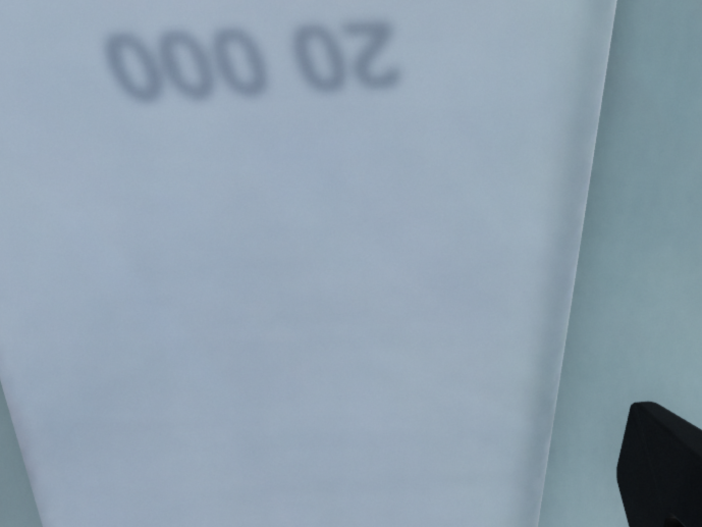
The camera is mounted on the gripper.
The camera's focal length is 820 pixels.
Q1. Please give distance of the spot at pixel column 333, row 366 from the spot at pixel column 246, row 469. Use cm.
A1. 2.0

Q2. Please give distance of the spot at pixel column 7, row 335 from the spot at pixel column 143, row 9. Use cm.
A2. 4.2

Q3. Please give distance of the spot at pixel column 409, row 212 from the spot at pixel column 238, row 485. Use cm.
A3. 4.5

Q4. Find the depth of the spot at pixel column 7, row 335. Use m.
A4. 0.093

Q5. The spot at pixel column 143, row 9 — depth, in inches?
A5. 2.9

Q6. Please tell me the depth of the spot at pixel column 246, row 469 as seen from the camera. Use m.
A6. 0.106

